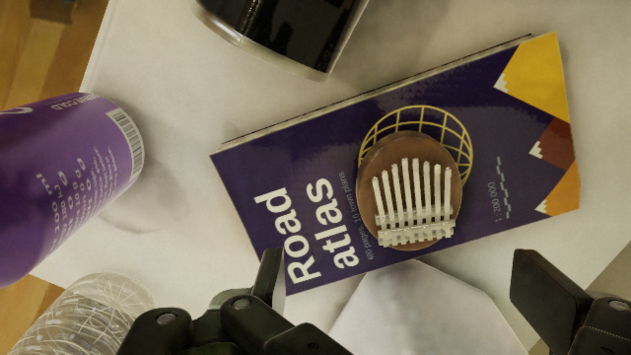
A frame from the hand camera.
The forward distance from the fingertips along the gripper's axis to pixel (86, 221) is 2.7 centimetres.
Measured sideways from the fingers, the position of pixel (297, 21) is 3.8 centimetres left.
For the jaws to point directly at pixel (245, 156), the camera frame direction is up.
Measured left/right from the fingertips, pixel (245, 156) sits 7.1 centimetres left.
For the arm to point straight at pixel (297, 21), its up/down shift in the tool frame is 9.3 centimetres up.
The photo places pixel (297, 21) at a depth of 15.3 centimetres.
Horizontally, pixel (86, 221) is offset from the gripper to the left.
